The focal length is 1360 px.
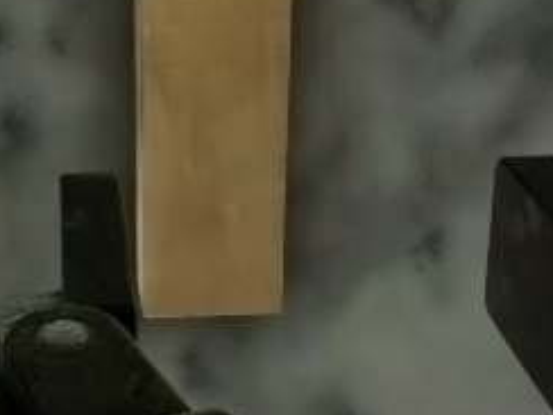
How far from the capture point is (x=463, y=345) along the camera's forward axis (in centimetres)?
27.0

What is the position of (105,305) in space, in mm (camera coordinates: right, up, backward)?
(-16, -9, -131)

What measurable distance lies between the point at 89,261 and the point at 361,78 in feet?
0.377

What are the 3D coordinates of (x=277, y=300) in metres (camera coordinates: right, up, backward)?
(0.000, -0.016, -0.243)

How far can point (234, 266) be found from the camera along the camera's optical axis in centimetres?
23.9

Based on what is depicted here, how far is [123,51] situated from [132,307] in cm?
11.2

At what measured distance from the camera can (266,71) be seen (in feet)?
0.740

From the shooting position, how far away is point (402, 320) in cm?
26.6

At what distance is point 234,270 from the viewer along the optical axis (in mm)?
239

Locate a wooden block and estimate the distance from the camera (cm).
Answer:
(209, 125), 22.8 cm

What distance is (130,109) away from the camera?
240mm

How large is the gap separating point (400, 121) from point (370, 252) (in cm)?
2.6

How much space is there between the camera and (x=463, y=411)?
0.906 feet

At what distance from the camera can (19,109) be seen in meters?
0.237
